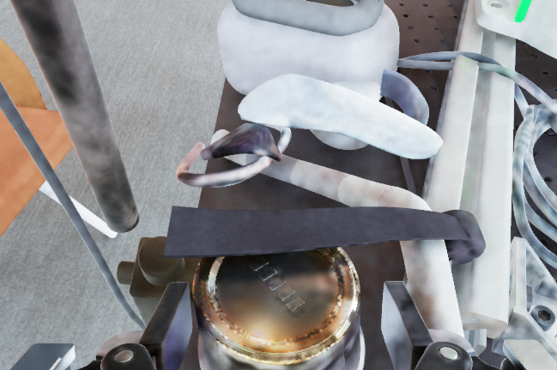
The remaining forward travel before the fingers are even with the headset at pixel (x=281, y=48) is 6 in.
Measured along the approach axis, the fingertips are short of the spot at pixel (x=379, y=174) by 5 in.
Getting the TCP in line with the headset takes 0 in to the left and 4 in up.
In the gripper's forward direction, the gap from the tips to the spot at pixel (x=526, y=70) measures 9 in.
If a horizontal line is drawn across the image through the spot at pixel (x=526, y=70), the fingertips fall below it.
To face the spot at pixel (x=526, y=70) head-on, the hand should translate 8 in to the right and 3 in up.
